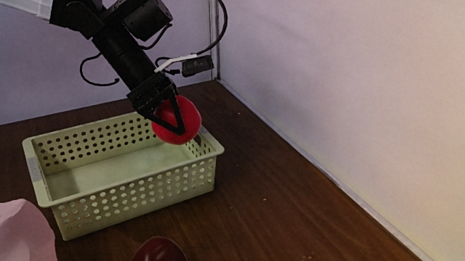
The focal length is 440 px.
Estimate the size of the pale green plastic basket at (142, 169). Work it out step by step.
Actual size ≈ 29.6 cm
Edge pixels: (35, 192), (217, 142)
Apparent size = √((217 − 35)² + (192 − 142)²) = 189 px
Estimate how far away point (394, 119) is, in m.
0.672
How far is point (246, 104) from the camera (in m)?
1.112
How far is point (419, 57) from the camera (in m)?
0.601
